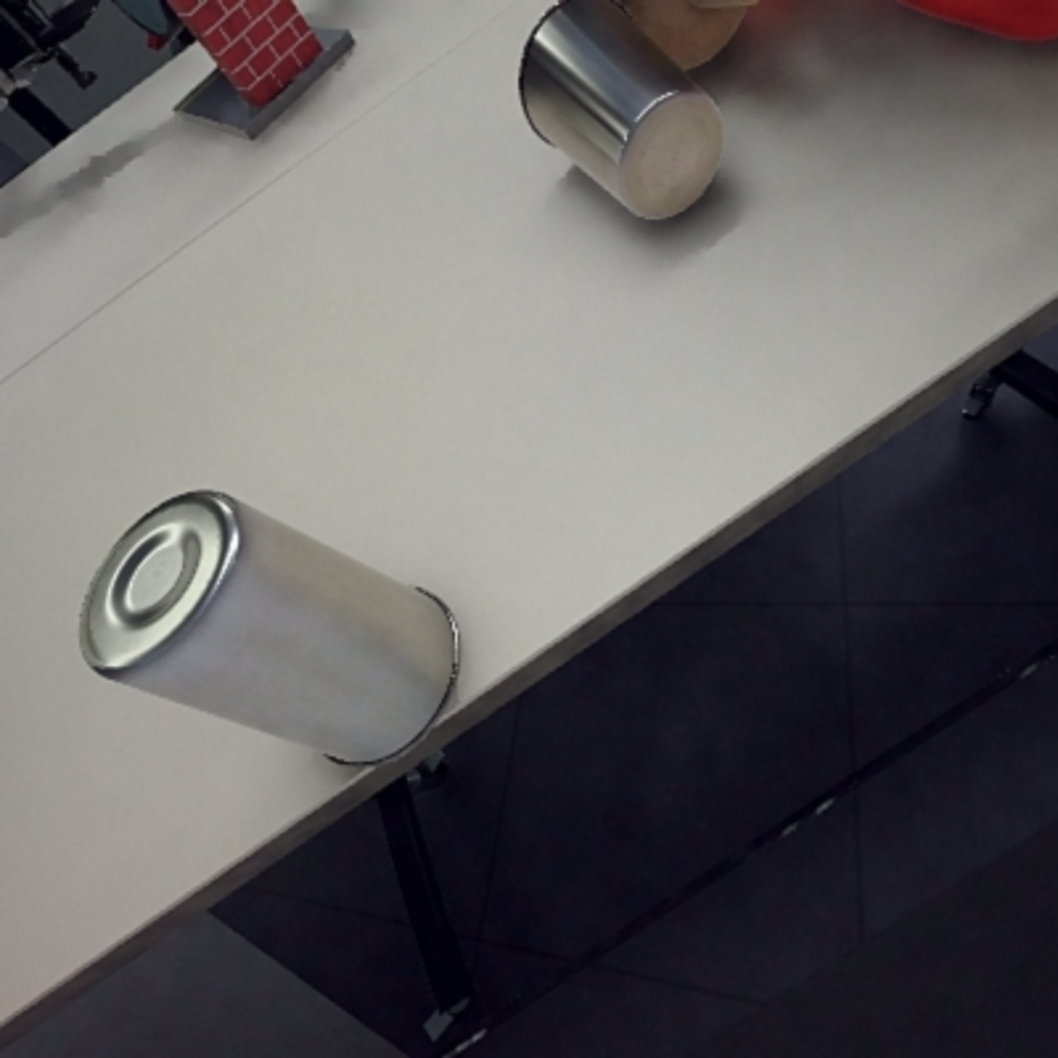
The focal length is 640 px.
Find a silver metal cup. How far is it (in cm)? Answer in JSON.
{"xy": [638, 144], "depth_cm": 23.1}
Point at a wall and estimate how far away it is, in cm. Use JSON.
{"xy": [281, 59], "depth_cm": 46.0}
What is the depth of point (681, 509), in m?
0.201
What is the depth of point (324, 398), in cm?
29.4
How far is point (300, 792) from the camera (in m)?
0.203
